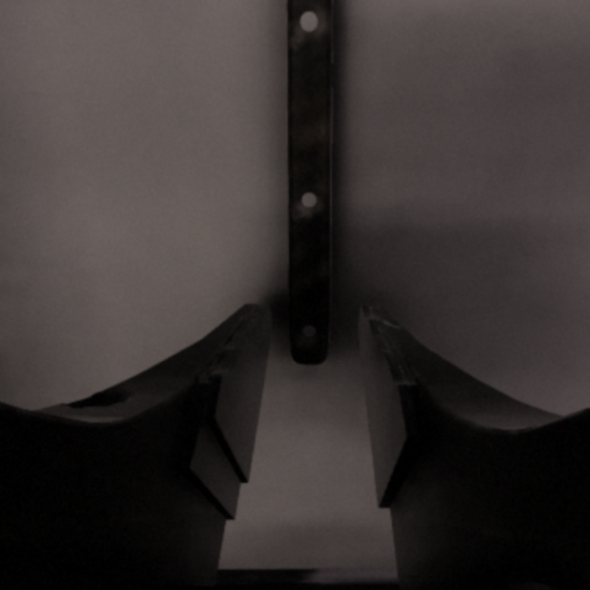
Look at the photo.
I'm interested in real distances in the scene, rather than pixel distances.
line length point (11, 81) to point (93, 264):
0.057 m
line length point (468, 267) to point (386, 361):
0.067 m
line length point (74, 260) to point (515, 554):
0.151 m
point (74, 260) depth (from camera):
0.153 m
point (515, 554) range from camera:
0.044 m
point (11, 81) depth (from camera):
0.128 m
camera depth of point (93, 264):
0.153 m
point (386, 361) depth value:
0.095 m
